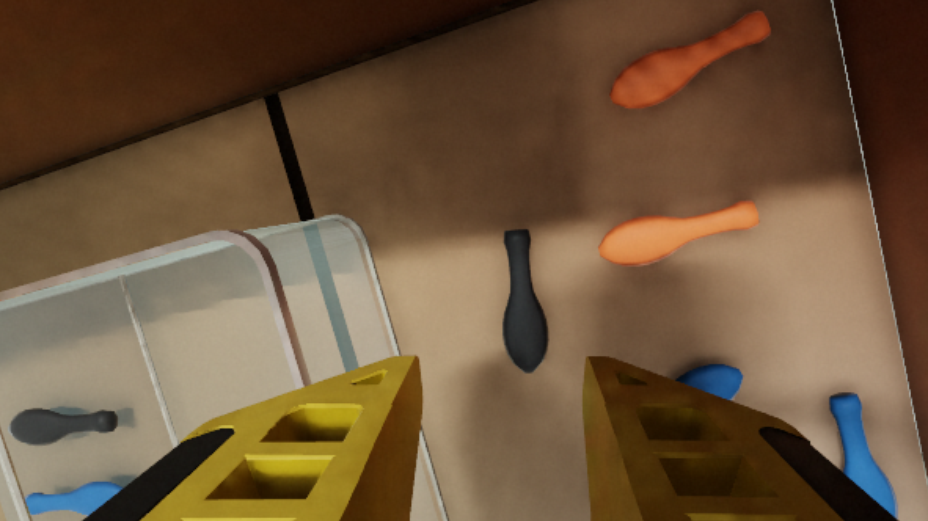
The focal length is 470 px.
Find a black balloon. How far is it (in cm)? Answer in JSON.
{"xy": [517, 324], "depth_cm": 15.5}
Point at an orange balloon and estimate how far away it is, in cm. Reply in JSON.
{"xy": [649, 74], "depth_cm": 14.2}
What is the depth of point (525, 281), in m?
0.155
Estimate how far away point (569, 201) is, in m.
0.154
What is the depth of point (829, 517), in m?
0.048
